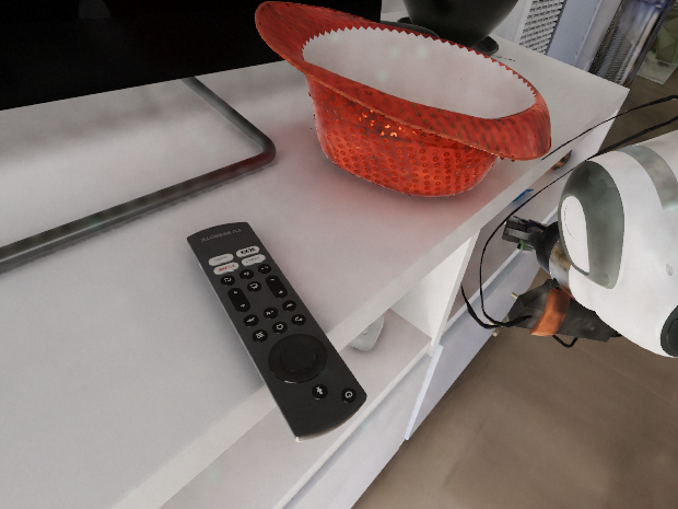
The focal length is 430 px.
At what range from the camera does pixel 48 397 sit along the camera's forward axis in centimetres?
22.9

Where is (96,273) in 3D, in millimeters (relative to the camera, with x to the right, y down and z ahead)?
(-136, 11, 287)

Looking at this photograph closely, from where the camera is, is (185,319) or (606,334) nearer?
(185,319)

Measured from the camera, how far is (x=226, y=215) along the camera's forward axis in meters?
0.335

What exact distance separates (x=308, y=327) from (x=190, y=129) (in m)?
0.261

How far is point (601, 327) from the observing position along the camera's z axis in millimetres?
471

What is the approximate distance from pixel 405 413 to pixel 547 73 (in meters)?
0.594

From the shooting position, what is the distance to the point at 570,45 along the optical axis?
6.653 feet

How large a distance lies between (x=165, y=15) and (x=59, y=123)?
12.8 cm

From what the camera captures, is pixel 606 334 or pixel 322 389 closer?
pixel 322 389

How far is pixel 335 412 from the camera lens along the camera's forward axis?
0.671 feet

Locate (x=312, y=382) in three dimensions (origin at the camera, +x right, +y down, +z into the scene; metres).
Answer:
(-0.010, 0.063, 0.216)

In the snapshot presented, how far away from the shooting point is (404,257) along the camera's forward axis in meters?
0.311

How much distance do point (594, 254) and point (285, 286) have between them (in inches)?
9.73

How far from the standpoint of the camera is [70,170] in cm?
36.1

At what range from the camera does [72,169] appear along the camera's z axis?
36.3 cm

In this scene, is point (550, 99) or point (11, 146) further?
point (550, 99)
